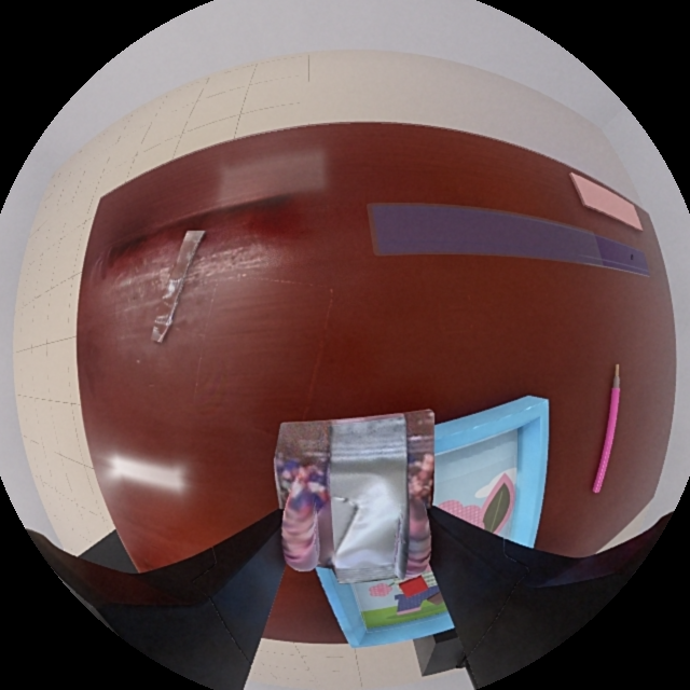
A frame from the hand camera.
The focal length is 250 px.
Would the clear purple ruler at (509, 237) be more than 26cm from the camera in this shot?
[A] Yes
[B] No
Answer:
[B] No
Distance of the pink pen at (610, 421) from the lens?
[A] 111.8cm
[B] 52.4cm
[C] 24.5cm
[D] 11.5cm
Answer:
[D] 11.5cm
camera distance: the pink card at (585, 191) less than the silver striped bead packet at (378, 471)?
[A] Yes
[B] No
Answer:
[B] No
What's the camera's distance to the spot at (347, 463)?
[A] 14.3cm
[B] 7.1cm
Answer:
[B] 7.1cm
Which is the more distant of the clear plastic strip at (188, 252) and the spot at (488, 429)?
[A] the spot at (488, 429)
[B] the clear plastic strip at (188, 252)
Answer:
[B] the clear plastic strip at (188, 252)
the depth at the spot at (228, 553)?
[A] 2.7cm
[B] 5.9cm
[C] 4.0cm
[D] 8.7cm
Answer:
[C] 4.0cm
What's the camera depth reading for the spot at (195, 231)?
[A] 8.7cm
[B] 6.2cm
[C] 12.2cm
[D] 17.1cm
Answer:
[C] 12.2cm
